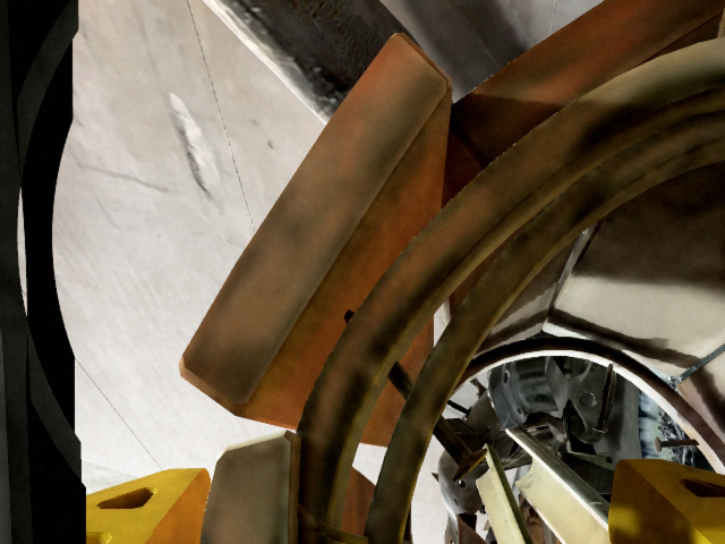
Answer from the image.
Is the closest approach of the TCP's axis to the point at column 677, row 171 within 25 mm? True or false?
False.
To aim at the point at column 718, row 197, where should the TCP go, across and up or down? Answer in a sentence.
The in-plane displacement between the gripper axis and the point at column 718, row 197 amounts to 62 mm right and 20 mm up.
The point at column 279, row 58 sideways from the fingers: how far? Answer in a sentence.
The sideways correction needed to align the end effector with the point at column 279, row 58 is 63 mm left.
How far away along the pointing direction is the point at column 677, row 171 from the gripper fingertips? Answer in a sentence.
In the pointing direction, the distance still to close between the jaws and the point at column 677, row 171 is 12 mm.
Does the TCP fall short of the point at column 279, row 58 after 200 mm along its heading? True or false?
True.
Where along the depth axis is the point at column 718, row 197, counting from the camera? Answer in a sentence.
In camera coordinates, the point at column 718, row 197 has a depth of 147 mm.
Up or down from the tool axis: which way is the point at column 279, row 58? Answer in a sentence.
For pointing at the point at column 279, row 58, the required vertical shift in the end effector's frame is down.
